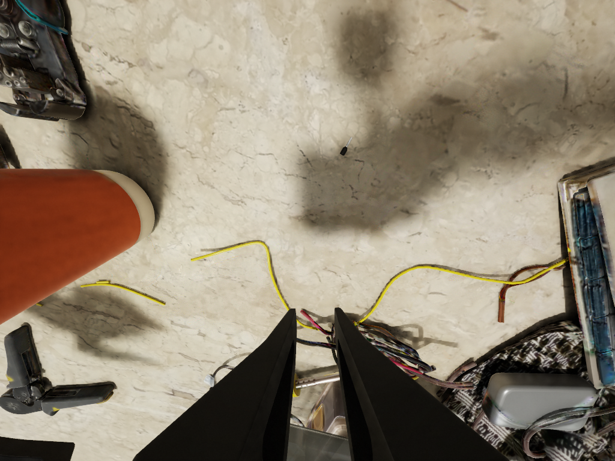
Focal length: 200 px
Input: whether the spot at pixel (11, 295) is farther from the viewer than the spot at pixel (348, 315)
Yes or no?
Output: No.
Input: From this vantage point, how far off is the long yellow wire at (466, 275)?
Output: 7.7 inches.
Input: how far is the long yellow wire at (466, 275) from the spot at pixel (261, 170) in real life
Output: 8.5 inches.
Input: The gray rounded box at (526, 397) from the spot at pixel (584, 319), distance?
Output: 3.8 inches.
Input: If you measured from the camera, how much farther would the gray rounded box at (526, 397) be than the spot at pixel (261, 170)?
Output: 1.2 inches.
